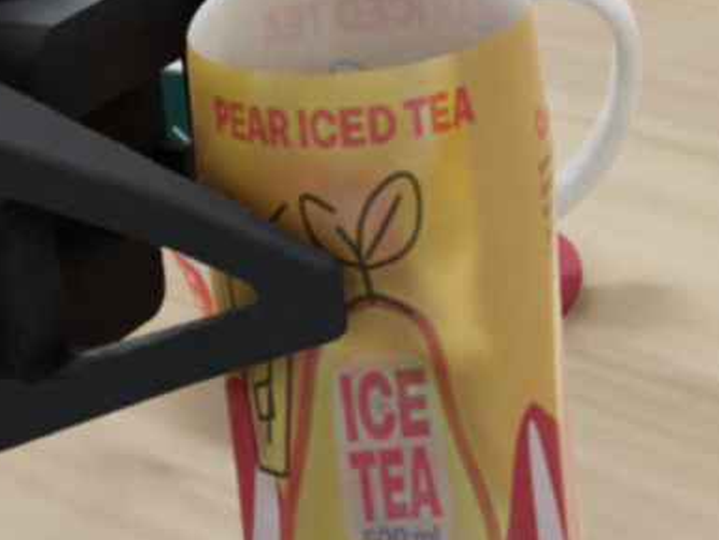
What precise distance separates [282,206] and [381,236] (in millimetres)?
18

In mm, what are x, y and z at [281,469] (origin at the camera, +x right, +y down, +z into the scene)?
(-14, 36, 588)

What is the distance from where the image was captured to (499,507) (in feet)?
1.927

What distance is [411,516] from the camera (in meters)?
0.589

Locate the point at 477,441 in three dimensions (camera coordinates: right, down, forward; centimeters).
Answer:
(2.1, 3.1, 58.2)

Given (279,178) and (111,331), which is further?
(111,331)

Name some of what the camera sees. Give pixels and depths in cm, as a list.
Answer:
- yellow drink bottle (381, 90): 55.7 cm
- green white mug (615, 114): 79.3 cm

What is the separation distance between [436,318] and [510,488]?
37 mm

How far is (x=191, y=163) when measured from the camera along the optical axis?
0.681 metres

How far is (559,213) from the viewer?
0.805 metres

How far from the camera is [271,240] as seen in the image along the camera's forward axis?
22.25 inches

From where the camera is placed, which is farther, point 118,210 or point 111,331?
point 111,331

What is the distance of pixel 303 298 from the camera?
1.859 feet

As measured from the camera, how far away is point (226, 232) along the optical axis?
56.7cm

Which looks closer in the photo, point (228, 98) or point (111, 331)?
point (228, 98)

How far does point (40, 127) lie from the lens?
57.7 centimetres

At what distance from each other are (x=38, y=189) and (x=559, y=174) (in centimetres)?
26.3

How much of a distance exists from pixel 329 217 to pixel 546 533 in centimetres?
7.5
